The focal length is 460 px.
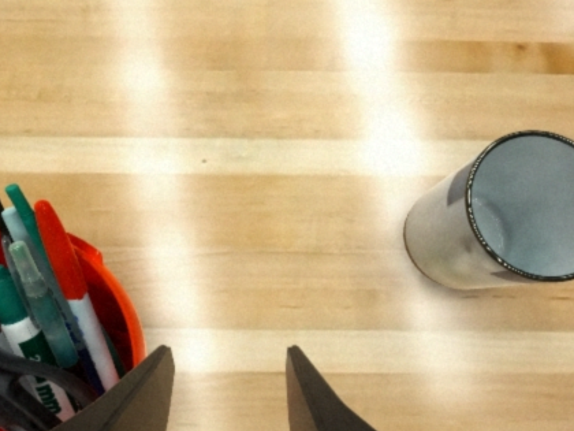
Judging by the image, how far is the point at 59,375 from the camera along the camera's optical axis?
0.680ft

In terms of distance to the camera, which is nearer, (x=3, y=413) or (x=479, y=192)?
(x=3, y=413)

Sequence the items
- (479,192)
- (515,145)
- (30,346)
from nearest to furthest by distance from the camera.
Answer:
(30,346)
(515,145)
(479,192)

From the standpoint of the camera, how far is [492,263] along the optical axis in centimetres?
22.1

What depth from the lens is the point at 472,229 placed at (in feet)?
0.717

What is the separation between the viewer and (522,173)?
0.270m

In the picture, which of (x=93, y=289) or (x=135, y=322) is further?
(x=93, y=289)

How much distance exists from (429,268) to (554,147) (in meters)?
0.094

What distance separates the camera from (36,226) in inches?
7.91

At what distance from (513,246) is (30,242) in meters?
0.281

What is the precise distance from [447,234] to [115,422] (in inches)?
8.12

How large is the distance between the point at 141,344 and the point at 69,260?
2.08 inches

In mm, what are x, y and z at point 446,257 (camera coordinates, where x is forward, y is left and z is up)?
(258, -87, -24)

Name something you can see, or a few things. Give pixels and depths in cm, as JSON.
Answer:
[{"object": "translucent writing utensil", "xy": [60, 348], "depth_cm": 22.4}, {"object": "cylinder", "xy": [521, 229], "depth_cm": 29.6}]

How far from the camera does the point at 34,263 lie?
0.691 feet

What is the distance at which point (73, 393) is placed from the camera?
20.5 cm

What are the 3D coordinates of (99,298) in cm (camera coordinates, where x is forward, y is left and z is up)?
(28.7, 12.3, -5.5)

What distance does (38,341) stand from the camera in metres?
0.225
